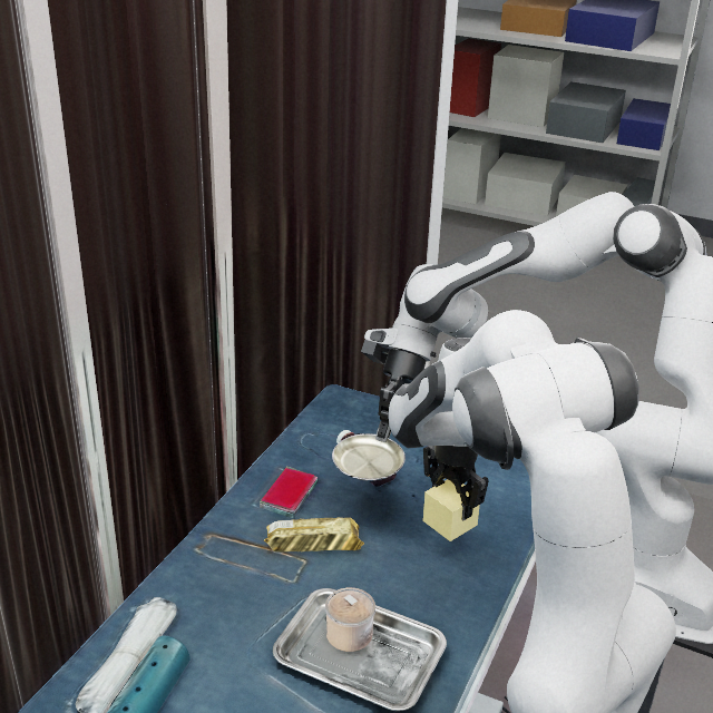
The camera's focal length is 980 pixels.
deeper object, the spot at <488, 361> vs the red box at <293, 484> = red box at <293, 484>
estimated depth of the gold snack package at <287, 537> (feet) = 5.9
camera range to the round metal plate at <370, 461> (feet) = 6.0
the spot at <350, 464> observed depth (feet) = 6.0
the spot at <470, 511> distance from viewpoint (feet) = 5.6
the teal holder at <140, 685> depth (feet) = 4.9
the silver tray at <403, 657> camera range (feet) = 5.3
